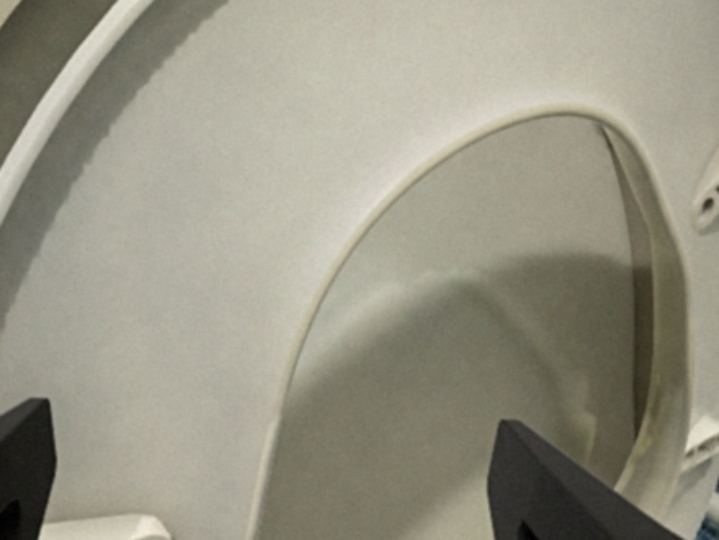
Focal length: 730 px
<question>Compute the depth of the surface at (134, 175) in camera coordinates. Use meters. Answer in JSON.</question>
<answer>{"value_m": 0.138}</answer>
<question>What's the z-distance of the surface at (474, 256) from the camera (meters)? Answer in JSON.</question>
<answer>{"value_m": 0.344}</answer>
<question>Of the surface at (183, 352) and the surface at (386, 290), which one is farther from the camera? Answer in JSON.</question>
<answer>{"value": "surface at (386, 290)"}</answer>
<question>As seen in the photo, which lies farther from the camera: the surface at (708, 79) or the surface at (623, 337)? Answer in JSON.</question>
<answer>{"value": "surface at (623, 337)"}</answer>
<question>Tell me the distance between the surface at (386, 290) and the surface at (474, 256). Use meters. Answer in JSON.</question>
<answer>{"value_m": 0.049}</answer>
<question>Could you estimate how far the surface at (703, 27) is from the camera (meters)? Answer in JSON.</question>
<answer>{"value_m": 0.235}</answer>
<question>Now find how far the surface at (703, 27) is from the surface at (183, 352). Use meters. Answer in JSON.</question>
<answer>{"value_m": 0.191}</answer>
